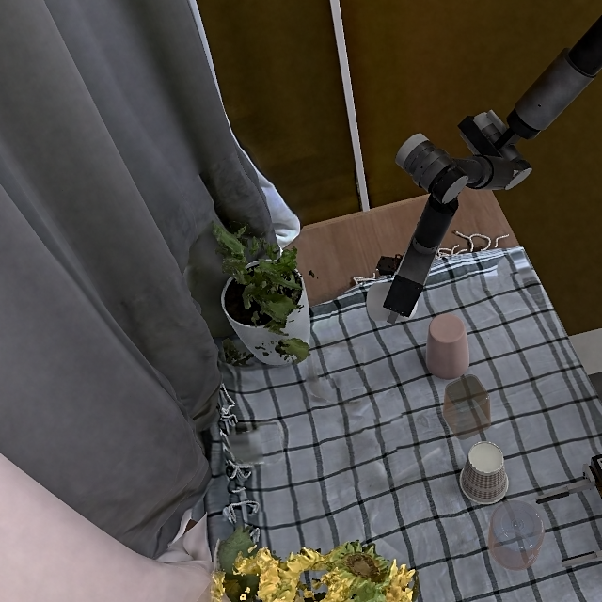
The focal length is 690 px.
Check: the yellow flower bouquet located at (242, 565) nearer than 1.1 m to camera?
yep
how far apart the yellow flower bouquet located at (242, 565) and the clear square cup located at (465, 397)
Answer in a sentence.
It comes to 0.43 m.
What depth does the camera see the brown checked paper cup located at (488, 459) at? Tell me briefly.
Depth: 1.01 m.
Find out if the clear square cup located at (465, 397) is farther than 1.8 m from the camera
nope
Find the distance between the pink cup located at (450, 339) and the camera. Answer in a sentence.
The camera is 1.12 m from the pink cup located at (450, 339).
Let me know the depth of pixel (472, 314). Tell me briefly.
Close to 1.27 m.
